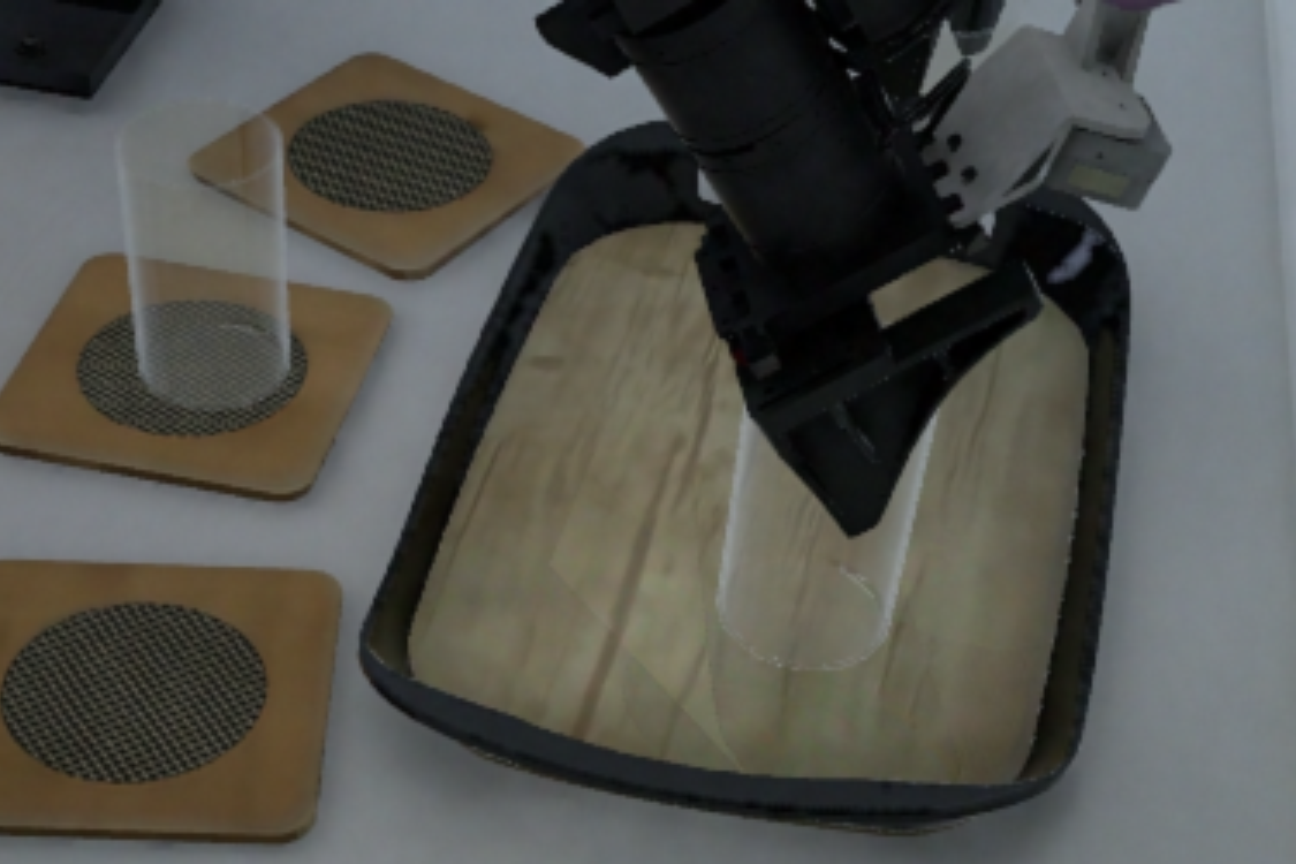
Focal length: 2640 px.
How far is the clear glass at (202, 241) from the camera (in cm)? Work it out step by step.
Actual size ≈ 13.2 cm
Edges: (197, 97), (208, 407)
Size in pixels = √((208 - 197)² + (407 - 97)²) = 310 px
Distance from the camera = focal length × actual size / size in pixels = 2640 × 13.2 / 310 = 112.4 cm
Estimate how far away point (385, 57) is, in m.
1.380
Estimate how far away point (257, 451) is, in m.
1.132
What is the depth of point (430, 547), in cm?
108.9
